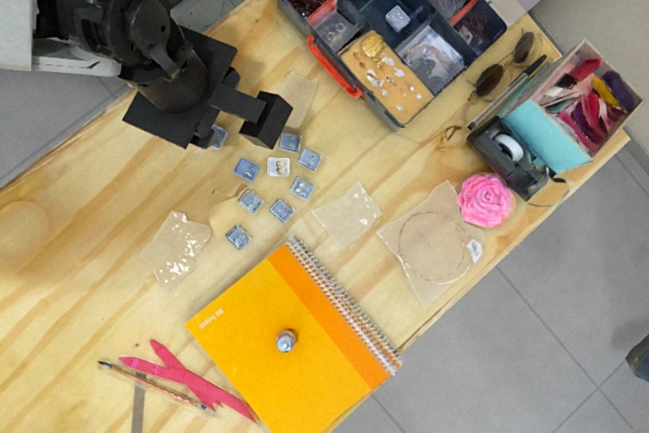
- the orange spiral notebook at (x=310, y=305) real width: 15.1 cm
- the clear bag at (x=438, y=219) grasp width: 9.6 cm
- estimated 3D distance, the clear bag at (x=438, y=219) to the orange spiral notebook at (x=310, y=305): 18.7 cm
